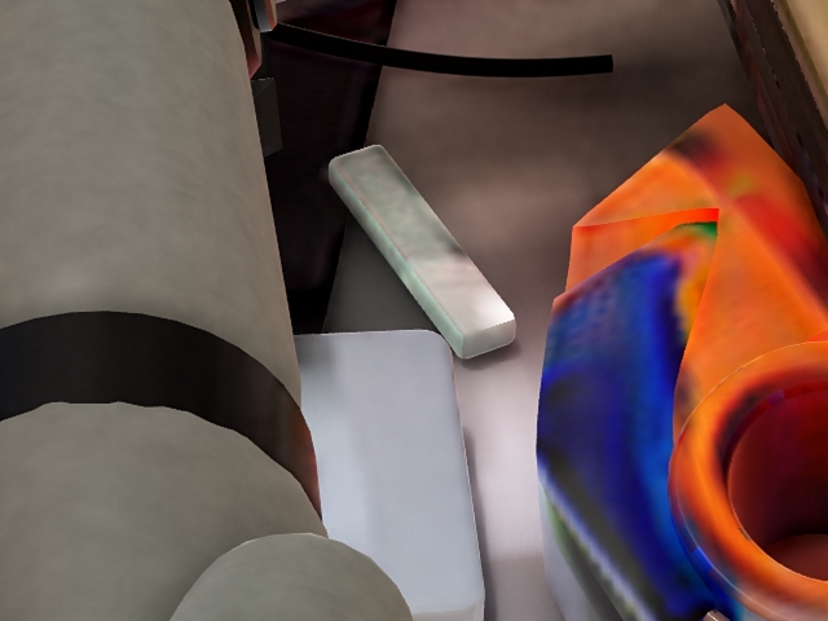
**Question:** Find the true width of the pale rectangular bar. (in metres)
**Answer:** Roughly 0.019 metres.

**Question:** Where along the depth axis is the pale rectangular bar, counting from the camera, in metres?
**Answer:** Roughly 0.794 metres.

